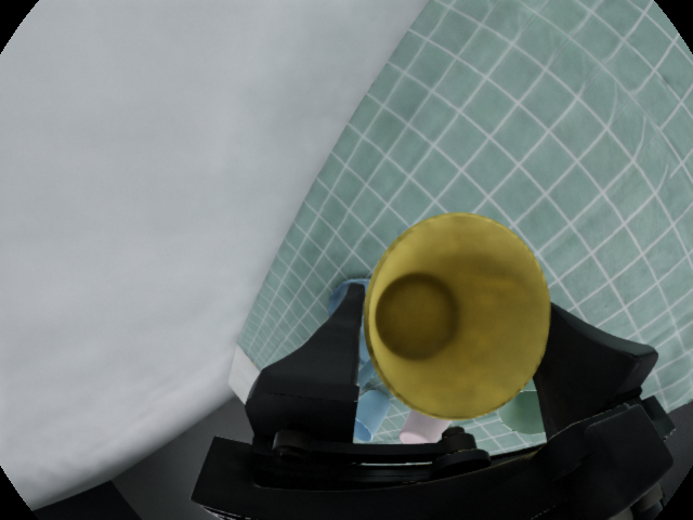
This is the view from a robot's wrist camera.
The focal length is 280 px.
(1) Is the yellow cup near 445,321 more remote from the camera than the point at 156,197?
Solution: no
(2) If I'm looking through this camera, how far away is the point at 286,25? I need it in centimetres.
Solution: approximately 15.1 cm
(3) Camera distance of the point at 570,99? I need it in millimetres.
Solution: approximately 164 mm
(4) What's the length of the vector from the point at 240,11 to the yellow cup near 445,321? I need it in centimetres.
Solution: approximately 24.3 cm
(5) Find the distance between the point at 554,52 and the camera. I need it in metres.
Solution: approximately 0.151 m
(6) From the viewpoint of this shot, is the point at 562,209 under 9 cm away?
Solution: no
